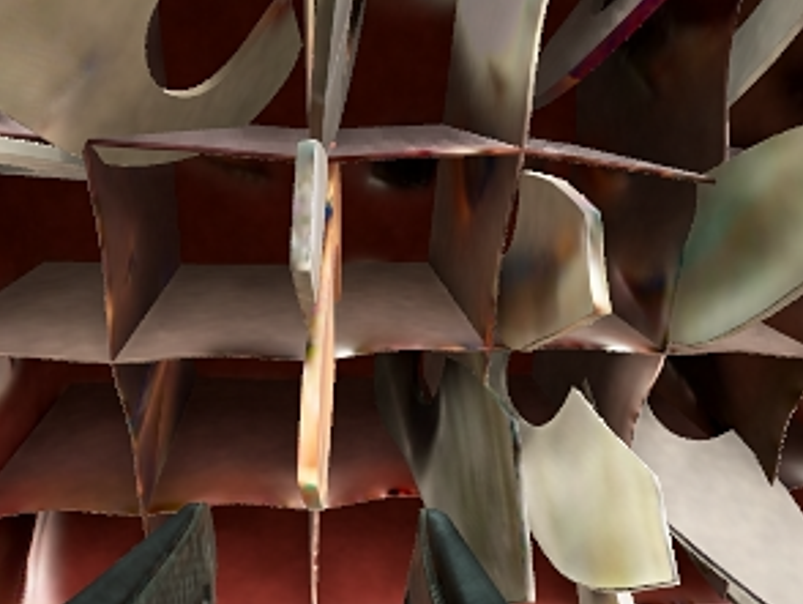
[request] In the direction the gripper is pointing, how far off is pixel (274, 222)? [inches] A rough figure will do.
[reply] Measured along the approach axis, the fingertips are short of pixel (274, 222) by 8 in.
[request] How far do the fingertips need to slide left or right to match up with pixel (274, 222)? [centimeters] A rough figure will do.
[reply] For the fingers to line up with pixel (274, 222), the hand should shift 3 cm left.
